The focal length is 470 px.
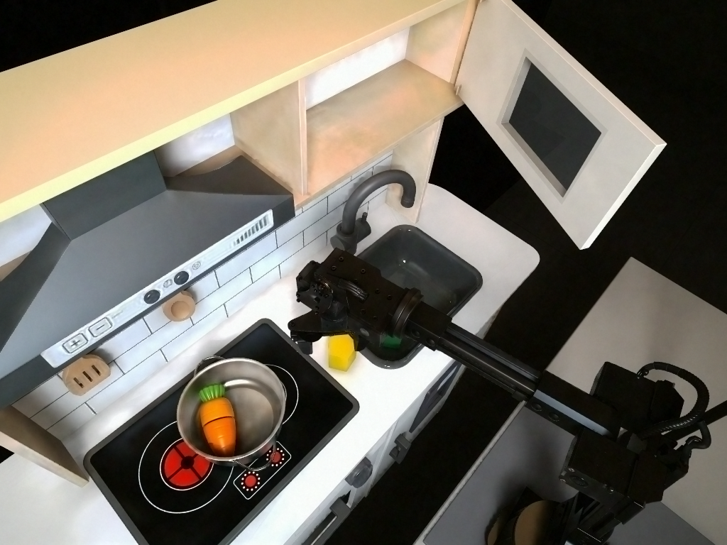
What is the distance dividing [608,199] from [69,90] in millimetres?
420

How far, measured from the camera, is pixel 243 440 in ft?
1.86

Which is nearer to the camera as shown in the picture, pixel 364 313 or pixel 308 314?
pixel 364 313

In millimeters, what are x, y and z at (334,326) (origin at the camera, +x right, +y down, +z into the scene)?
(-31, 58, 510)

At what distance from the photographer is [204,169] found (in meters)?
0.47

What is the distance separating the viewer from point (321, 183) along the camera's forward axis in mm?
472

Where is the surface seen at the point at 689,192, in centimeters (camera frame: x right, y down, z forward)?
(124.1, -30.4, 178.5)

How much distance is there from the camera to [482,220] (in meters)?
0.83

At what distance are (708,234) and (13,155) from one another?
1985 millimetres

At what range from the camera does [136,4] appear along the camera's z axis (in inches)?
40.61

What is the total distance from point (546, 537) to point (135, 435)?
502 millimetres

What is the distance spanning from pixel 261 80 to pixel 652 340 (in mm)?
834

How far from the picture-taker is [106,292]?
0.34m

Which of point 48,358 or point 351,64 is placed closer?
point 48,358

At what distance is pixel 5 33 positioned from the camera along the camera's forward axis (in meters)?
0.92

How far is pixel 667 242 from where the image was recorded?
5.303 ft

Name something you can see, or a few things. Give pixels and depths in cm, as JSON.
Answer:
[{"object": "tap spout", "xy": [352, 209], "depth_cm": 68.2}, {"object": "microwave door", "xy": [557, 122], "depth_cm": 43.9}, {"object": "carrot", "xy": [215, 434], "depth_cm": 53.6}]

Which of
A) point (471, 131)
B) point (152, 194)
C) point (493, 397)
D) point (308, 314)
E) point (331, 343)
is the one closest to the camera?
point (152, 194)
